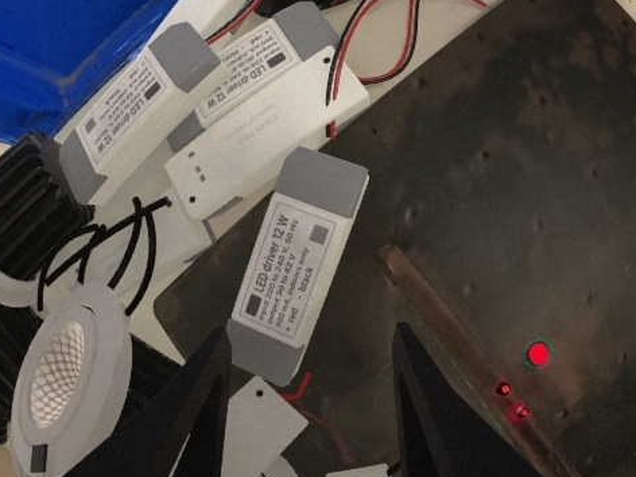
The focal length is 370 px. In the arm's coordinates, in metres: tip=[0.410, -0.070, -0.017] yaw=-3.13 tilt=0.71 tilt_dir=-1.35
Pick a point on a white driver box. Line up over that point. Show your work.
White driver box: at (282, 286)
Spot straight below the gripper: (331, 311)
Gap right in the picture ≈ -0.015 m
Gap up in the picture ≈ 0.014 m
Picture right, in the arm's axes = (cos(yaw), sin(yaw)) = (cos(-3.13), sin(-3.13)) = (-1.000, -0.012)
Picture up, in the arm's axes = (-sin(yaw), cos(yaw)) = (0.012, -1.000)
Move = gap right × picture right + gap up × picture up = -0.015 × (-1.000, -0.012) + 0.014 × (0.012, -1.000) = (0.015, -0.014) m
Goal = tip + move = (0.410, -0.070) + (0.015, -0.014) = (0.425, -0.084) m
Length of the move = √(0.015² + (-0.014)²) = 0.021 m
Lined up already (within 0.02 m)? 0.021 ≥ 0.02, so no
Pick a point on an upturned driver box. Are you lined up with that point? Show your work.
Upturned driver box: at (291, 96)
Spot straight below the gripper: (331, 311)
Gap right in the picture ≈ -0.014 m
Gap up in the picture ≈ 0.089 m
Picture right, in the arm's axes = (cos(yaw), sin(yaw)) = (cos(-3.13), sin(-3.13)) = (-1.000, -0.012)
Picture up, in the arm's axes = (-sin(yaw), cos(yaw)) = (0.012, -1.000)
Move = gap right × picture right + gap up × picture up = -0.014 × (-1.000, -0.012) + 0.089 × (0.012, -1.000) = (0.015, -0.089) m
Goal = tip + move = (0.410, -0.070) + (0.015, -0.089) = (0.425, -0.159) m
Length of the move = √(0.015² + (-0.089)²) = 0.090 m
Lined up (within 0.02 m)? 0.090 ≥ 0.02, so no
